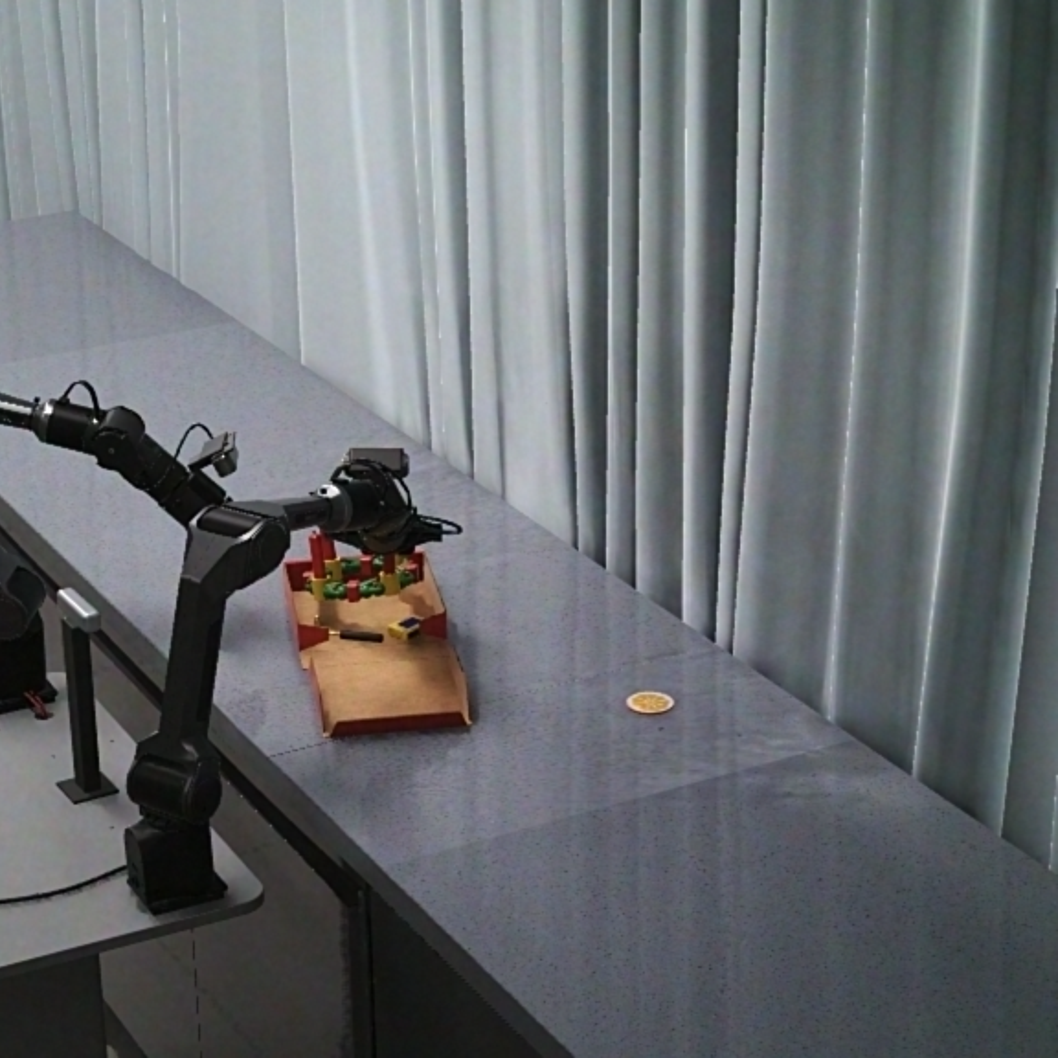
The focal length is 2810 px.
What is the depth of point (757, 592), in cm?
340.2
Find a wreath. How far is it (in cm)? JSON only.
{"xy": [405, 577], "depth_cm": 355.4}
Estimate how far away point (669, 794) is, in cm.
313.0
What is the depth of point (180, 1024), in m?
3.841
